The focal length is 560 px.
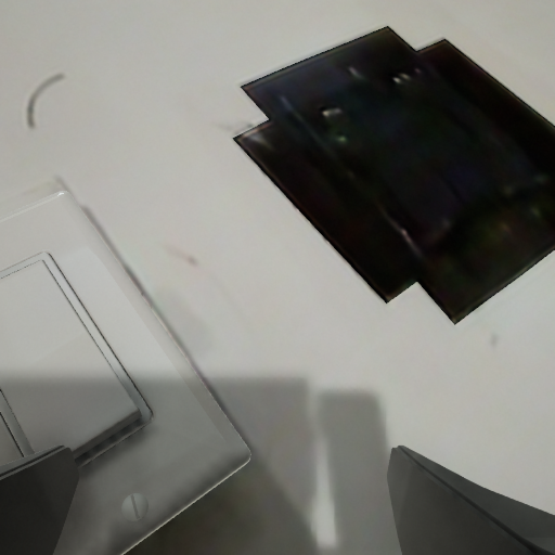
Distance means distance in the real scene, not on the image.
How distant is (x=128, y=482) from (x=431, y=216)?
0.163 meters

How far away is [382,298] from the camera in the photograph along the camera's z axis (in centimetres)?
21.5

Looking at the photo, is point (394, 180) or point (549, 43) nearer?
point (394, 180)

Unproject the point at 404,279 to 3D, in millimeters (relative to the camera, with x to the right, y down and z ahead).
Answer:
(51, 1, 221)

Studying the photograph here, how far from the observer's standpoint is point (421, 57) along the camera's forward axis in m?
0.296

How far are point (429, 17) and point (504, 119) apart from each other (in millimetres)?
83

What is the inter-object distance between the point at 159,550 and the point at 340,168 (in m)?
0.166

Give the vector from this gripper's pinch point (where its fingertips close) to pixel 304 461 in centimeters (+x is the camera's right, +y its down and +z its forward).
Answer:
(1.9, 1.7, 5.1)

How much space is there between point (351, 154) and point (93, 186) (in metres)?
0.113

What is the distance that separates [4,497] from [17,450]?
51 millimetres

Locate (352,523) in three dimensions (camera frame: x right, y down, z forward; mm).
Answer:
(23, 76, 172)

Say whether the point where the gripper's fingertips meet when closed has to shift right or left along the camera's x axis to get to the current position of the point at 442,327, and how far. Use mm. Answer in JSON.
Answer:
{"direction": "right", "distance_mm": 73}

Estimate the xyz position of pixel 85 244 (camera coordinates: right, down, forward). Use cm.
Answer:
(-6.2, -1.1, 17.8)

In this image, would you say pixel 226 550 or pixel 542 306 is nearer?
pixel 226 550

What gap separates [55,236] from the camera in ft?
0.584

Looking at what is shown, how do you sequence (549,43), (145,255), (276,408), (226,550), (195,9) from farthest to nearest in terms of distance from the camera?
(549,43) > (195,9) > (145,255) > (276,408) > (226,550)

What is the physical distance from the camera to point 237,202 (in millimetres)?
230

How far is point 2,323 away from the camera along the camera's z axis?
159mm

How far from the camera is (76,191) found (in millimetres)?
223

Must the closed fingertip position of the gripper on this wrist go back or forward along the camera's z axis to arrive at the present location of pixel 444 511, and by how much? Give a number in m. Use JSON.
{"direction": "back", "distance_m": 0.040}

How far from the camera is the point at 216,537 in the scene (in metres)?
0.165

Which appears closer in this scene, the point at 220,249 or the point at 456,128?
the point at 220,249

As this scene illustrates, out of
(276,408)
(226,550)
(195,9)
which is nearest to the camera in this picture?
(226,550)

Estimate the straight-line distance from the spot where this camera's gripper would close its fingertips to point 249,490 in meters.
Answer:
0.050

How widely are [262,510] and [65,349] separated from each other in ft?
0.250

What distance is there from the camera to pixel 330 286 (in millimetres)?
215

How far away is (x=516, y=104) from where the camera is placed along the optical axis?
0.939 feet
